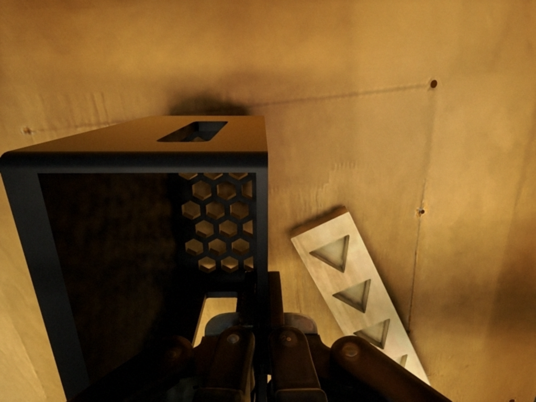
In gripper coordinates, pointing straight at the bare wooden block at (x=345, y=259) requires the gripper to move down.
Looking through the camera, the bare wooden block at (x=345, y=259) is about 27 centimetres away.
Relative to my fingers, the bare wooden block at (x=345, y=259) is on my right.
